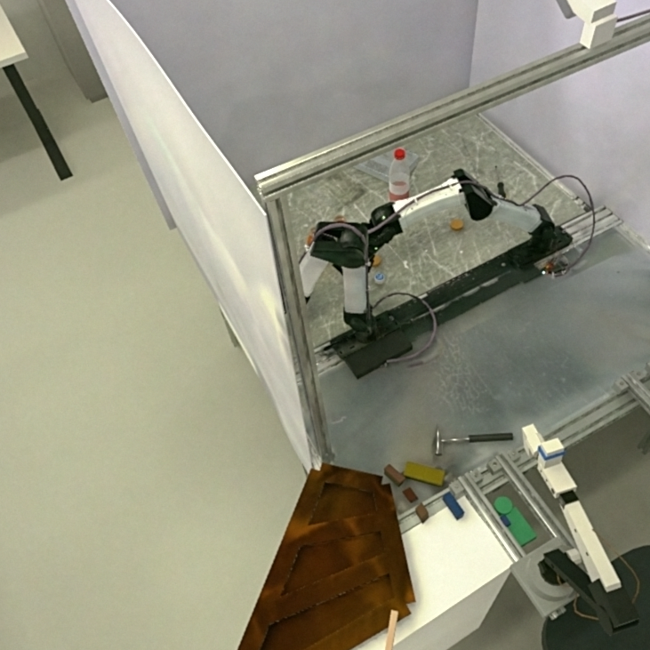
1. From the camera, how far is the translucent bottle at (398,175)?
The camera is 199cm from the translucent bottle at (398,175).
2. Please tell me whether the spot at pixel (485,221) or the hammer at (477,437) is farther from the camera.
The spot at pixel (485,221), it's more distant.
3. Please compare the spot at pixel (387,186) and the yellow block at (434,477) and say which is nearer to the camera.
Looks like the yellow block at (434,477).
4. Between the spot at pixel (429,378) and the brown wooden tray at (324,581), which is at greater depth?
I'd go with the spot at pixel (429,378).
5. What is the direct line distance between the brown wooden tray at (324,581) and the translucent bottle at (398,175)?
Around 118cm.
6. If I drew a straight line from the hammer at (477,437) to the yellow block at (434,477), how long would it be?
My estimate is 16cm.
